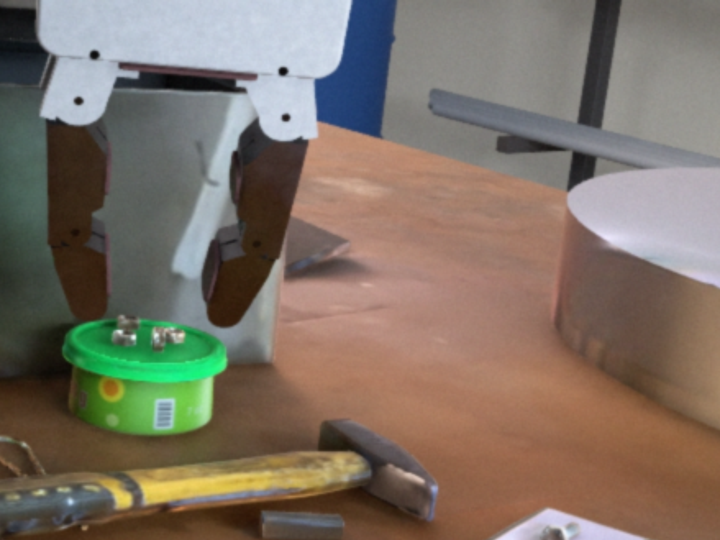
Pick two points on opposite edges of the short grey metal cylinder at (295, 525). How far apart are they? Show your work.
Actual span ≈ 4.2 cm
Edge pixels: (259, 524), (342, 528)
Span in pixels = √((342 - 259)² + (528 - 524)²) = 83 px
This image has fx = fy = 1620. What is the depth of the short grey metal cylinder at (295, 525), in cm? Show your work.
Distance from the camera = focal length × actual span / span in pixels = 1620 × 4.2 / 83 = 82.0 cm
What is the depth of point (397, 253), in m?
1.460
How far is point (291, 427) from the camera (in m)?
0.980
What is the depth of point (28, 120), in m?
0.964
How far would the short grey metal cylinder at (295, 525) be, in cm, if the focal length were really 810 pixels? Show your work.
Distance from the camera = focal length × actual span / span in pixels = 810 × 4.2 / 83 = 41.0 cm
